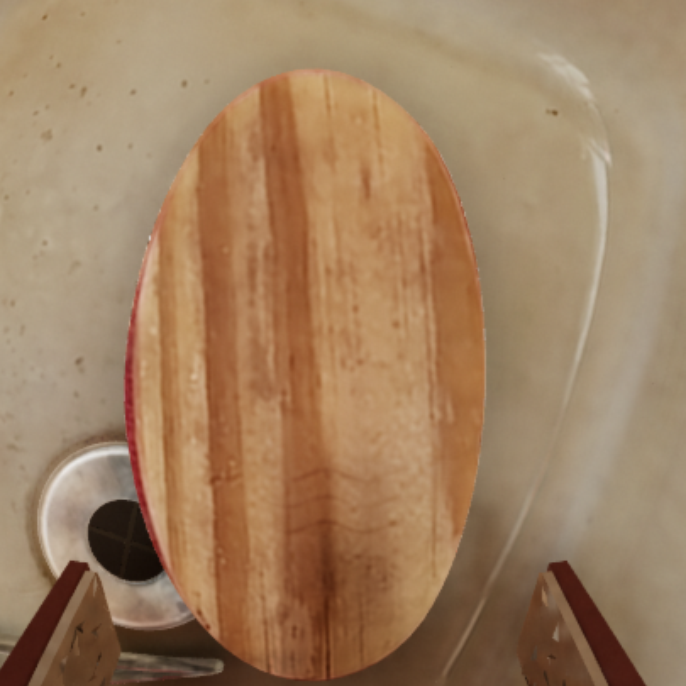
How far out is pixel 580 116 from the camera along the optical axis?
0.146m

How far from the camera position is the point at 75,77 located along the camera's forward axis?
0.457 ft

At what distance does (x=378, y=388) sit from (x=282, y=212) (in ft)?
0.129

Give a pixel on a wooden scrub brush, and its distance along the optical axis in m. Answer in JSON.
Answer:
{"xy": [287, 558], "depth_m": 0.109}

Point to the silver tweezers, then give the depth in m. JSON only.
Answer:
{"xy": [129, 661], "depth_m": 0.137}

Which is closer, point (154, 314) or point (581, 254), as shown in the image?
point (154, 314)

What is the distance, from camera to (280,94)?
0.106 metres

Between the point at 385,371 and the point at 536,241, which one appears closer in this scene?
the point at 385,371

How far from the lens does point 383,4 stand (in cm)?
14.1

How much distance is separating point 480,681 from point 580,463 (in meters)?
0.073

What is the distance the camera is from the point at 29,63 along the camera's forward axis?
0.454 ft

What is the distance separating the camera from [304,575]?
4.28 inches

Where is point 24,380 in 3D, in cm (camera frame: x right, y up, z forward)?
(-9.0, -1.2, 14.1)

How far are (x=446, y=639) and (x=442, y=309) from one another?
0.335 feet

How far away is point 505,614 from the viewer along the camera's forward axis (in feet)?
0.483

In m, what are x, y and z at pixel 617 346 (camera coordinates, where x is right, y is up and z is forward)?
(0.078, -0.002, 0.146)

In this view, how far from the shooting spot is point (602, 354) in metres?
0.147
